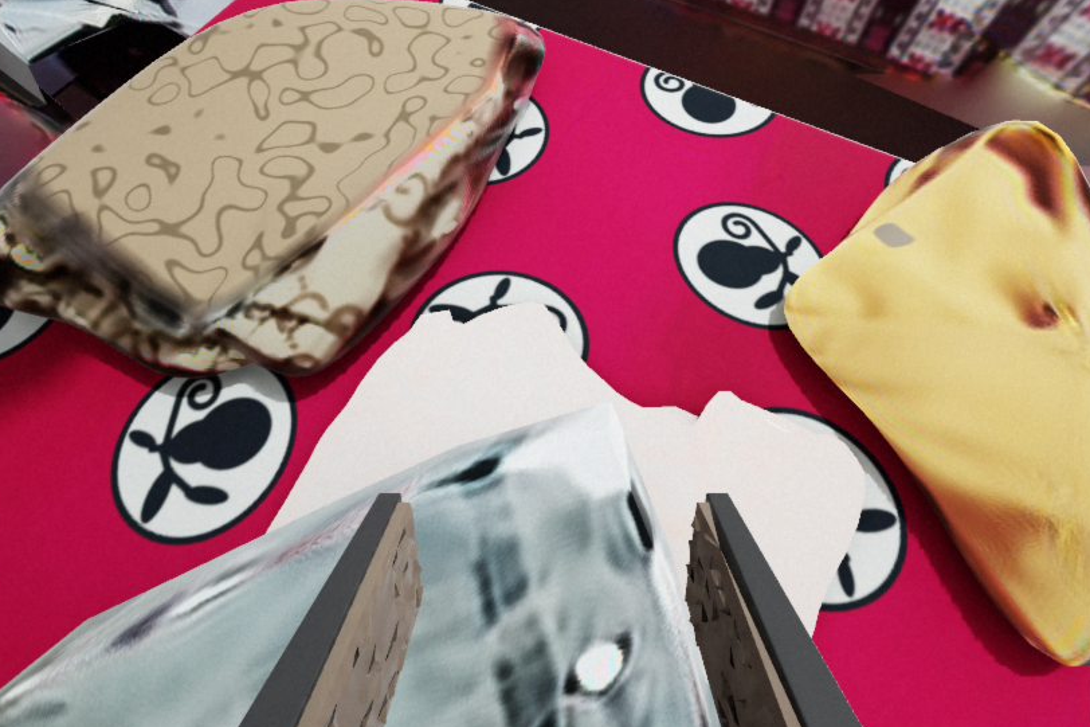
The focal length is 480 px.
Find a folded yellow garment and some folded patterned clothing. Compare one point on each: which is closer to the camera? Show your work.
Folded yellow garment: pixel (1030, 479), depth ≈ 24.9 cm
Folded patterned clothing: pixel (250, 122), depth ≈ 36.2 cm
Comparison: 24.9 < 36.2
Closer to the camera: folded yellow garment
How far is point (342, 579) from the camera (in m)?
0.071
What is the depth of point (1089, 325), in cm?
28.7
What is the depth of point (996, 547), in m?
0.255
